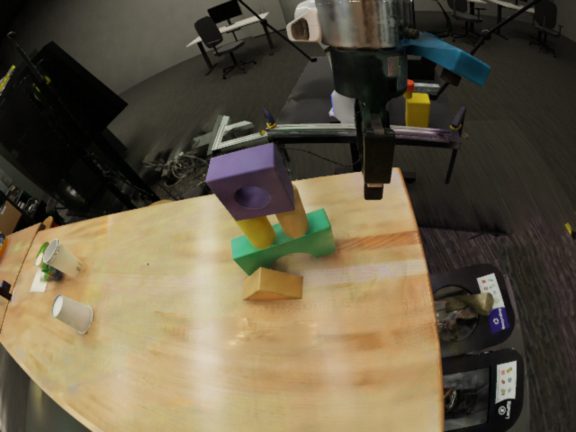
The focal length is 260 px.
Checking the purple block @ (262, 185) against pixel (534, 210), the one with less depth is the purple block @ (262, 185).
Seen from the camera, the triangle block @ (267, 291) lies at a depth of 359 millimeters.
Pixel (224, 363) is at a depth of 345 millimeters.
The green arch block @ (256, 258) is at a depth of 379 millimeters.
The distance between the camera and the orange cylinder block @ (293, 224) comes out to 334 millimeters.
A string stretched from the green arch block @ (256, 258) to the purple block @ (262, 185) would measure 156 millimeters.
Along the viewing axis, pixel (138, 272) lies beyond pixel (170, 333) by 108 millimeters.
The 3D distance between the triangle block @ (267, 291) and the orange cylinder block @ (293, 224) comes to 107 millimeters.
